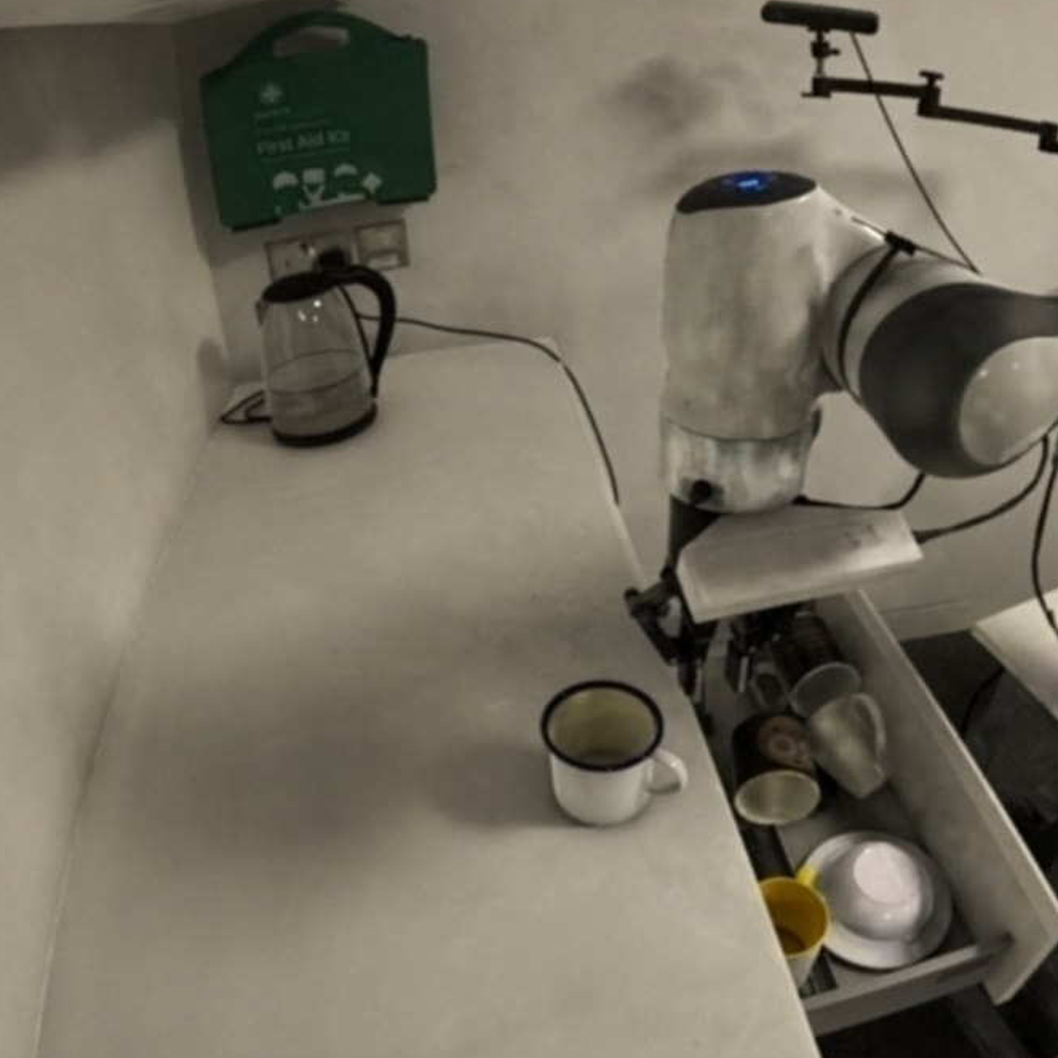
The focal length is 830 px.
distance from camera to the clear glass kettle at (322, 334)	40.8 in
width of the white mug at (600, 782) in scene	3.7 in
Euclidean the clear glass kettle at (322, 334)–the white mug at (600, 782)	30.8 in
